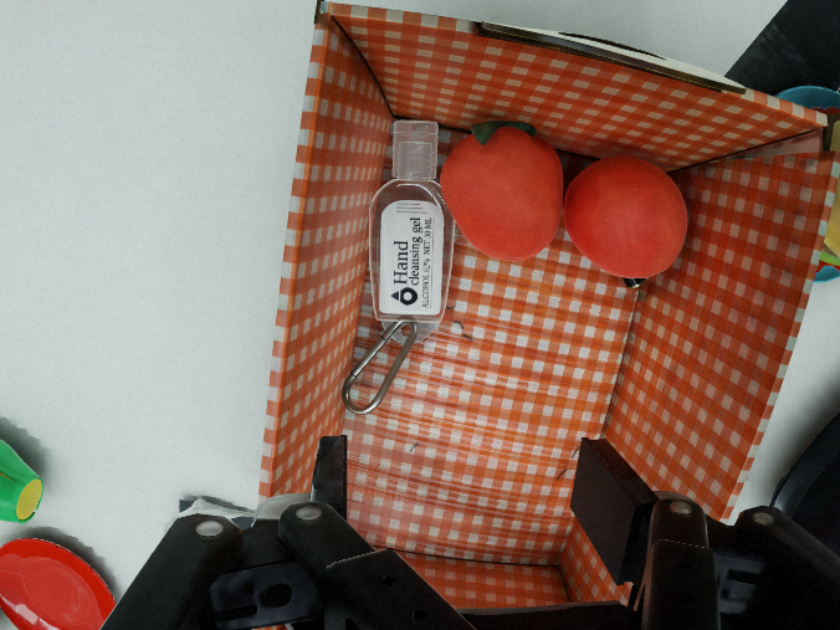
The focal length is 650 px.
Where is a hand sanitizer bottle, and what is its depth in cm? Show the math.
Position in the image: (413, 262)
Edge pixels: (387, 392), (428, 120)
Size in the image = sqrt((428 - 387)^2 + (392 - 120)^2) = 275 px
Real size: about 11.8 cm
Distance from the camera = focal length * real size / size in the image = 650 * 11.8 / 275 = 27.9 cm
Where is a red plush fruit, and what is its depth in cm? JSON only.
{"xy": [608, 224], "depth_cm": 22.1}
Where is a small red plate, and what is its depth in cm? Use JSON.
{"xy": [32, 573], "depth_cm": 38.5}
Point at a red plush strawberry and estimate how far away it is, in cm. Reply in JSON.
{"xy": [498, 208], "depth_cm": 23.1}
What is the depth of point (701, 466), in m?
0.234
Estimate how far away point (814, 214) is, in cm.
17.8
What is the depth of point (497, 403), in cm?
30.6
